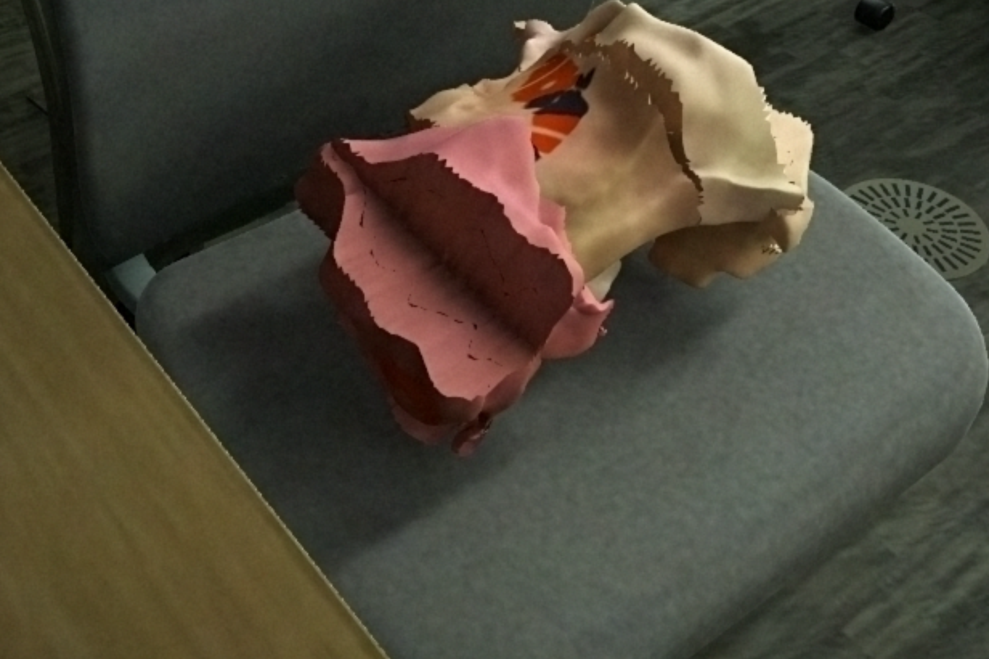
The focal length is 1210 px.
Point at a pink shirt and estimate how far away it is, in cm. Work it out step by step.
Location: (421, 302)
Opposite edges: (391, 138), (518, 399)
Span in the image = √((518 - 391)² + (399 - 138)²) = 290 px
True span ≈ 16.8 cm
Depth = focal length × true span / span in the image = 1210 × 16.8 / 290 = 70.1 cm
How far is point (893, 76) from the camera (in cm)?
200.8
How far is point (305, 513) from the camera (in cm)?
67.3
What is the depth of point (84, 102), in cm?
75.5
